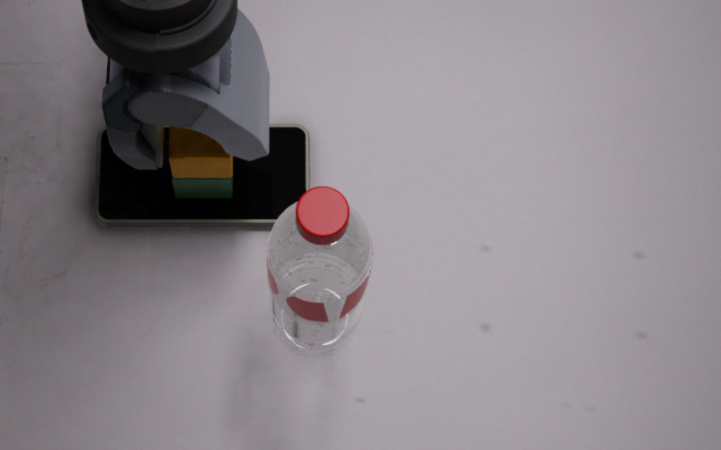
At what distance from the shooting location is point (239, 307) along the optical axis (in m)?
1.052

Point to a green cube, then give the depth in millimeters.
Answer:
[195,187], 1042 millimeters

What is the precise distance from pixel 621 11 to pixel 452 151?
0.571ft

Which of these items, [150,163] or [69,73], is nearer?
[150,163]

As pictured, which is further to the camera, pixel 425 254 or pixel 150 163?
pixel 425 254

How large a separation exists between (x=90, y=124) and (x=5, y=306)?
147 millimetres

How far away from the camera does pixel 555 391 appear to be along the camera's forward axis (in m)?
1.043

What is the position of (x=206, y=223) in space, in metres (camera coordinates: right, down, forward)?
(-0.109, -0.001, 1.059)

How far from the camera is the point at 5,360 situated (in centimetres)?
103.3

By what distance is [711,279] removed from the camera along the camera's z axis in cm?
107.4

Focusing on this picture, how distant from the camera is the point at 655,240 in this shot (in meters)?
1.082

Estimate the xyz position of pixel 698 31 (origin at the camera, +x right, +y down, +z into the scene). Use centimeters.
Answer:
(25.6, -14.6, 113.7)

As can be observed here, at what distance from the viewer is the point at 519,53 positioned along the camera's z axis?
1.124 meters

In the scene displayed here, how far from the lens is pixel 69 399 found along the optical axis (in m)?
1.026

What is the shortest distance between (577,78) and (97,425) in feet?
1.414

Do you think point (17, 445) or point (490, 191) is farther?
point (490, 191)

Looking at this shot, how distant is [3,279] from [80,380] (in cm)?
9.1

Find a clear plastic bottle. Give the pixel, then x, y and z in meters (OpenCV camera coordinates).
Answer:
(324, 305), at (-0.022, 0.048, 0.904)

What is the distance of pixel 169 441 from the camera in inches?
40.16
